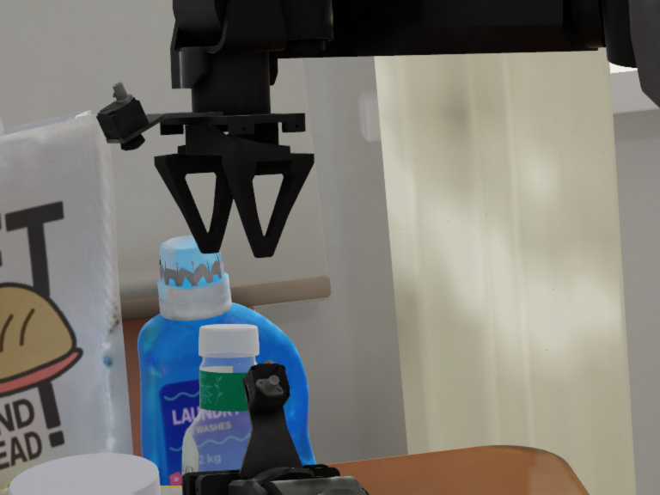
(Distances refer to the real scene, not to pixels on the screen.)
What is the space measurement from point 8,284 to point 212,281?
0.17 m

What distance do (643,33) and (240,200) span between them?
0.32m

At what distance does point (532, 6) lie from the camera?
2020mm

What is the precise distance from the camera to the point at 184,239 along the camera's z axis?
7.434 feet

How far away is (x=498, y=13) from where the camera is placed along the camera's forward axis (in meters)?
2.03

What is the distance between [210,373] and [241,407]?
34mm

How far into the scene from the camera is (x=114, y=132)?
6.036 ft

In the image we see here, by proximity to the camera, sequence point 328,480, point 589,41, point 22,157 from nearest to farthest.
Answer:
point 328,480
point 589,41
point 22,157

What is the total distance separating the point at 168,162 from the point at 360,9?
0.979 ft

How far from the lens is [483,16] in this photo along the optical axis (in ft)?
6.69

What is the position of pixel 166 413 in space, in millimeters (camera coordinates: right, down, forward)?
(-140, 142, 2253)

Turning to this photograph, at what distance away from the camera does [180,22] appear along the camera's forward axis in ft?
6.23

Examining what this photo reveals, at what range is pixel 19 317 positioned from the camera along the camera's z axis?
88.72 inches

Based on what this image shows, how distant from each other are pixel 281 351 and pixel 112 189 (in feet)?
0.67

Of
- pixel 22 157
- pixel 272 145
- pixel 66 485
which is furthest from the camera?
pixel 22 157

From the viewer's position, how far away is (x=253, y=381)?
1810 mm

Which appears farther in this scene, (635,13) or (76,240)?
(76,240)

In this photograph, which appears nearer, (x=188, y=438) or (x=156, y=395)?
(x=188, y=438)

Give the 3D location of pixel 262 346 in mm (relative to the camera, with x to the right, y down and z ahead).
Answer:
(-58, 86, 2270)

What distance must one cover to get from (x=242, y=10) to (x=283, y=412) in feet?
0.94

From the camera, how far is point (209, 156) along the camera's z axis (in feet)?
6.35

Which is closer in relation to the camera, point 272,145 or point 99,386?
point 272,145

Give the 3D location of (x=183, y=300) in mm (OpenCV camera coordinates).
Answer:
(-125, 45, 2239)
